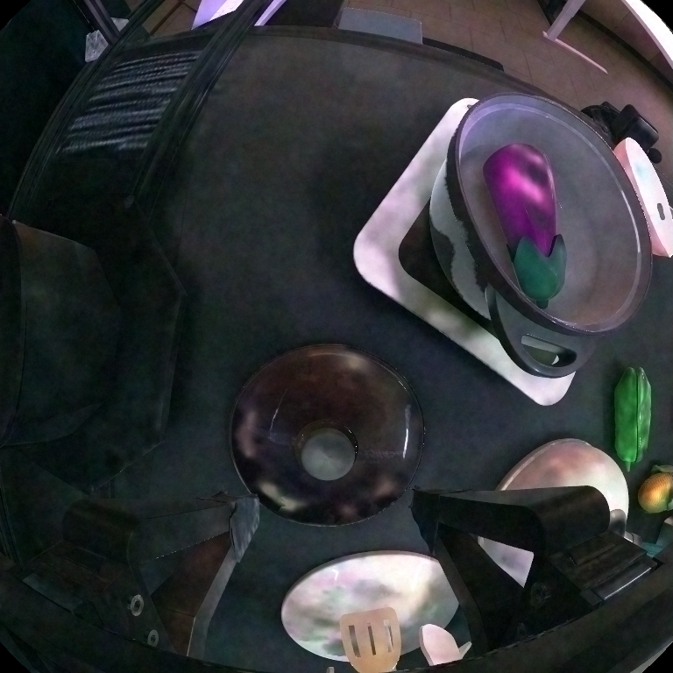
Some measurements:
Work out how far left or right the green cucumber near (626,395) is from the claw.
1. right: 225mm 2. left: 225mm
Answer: 1. right: 225mm
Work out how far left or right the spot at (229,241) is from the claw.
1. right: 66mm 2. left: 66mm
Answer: 2. left: 66mm
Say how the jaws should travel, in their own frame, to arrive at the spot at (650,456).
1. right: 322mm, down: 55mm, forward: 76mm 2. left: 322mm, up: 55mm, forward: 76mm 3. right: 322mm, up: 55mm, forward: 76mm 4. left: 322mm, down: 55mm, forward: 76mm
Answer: 1. right: 322mm, down: 55mm, forward: 76mm
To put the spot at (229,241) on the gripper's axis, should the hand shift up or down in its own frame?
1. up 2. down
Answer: 1. up
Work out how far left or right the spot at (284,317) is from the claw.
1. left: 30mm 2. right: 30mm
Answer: 1. left: 30mm
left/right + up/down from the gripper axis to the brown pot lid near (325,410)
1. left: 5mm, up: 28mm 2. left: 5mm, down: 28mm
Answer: 1. left: 5mm, up: 28mm
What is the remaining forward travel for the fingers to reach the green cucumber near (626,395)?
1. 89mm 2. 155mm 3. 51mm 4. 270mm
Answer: 3. 51mm
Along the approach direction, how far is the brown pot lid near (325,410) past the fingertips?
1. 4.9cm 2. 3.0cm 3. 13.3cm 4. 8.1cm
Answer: 1. 4.9cm
